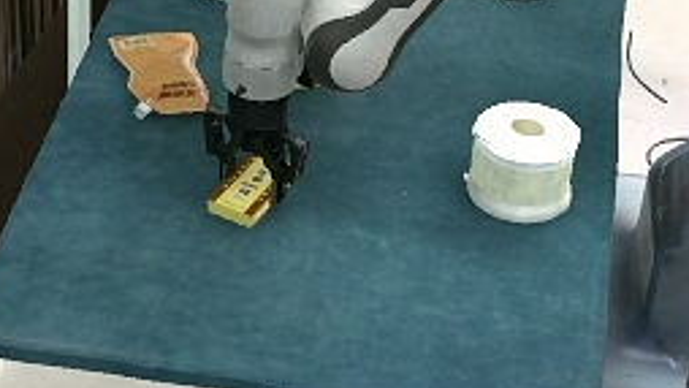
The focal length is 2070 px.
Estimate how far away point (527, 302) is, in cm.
244.0
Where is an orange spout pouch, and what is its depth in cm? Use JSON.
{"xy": [172, 55], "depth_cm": 277.2}
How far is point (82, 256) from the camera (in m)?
2.455
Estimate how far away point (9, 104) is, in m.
3.114
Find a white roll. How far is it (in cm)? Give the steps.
Pixel: (538, 177)
Endpoints: (511, 221), (531, 103)
Apparent size = √((531 - 511)² + (221 - 103)²) = 120 px
True size ≈ 15.3 cm
Depth = focal length · true size / apparent size = 2070 · 15.3 / 120 = 263.9 cm
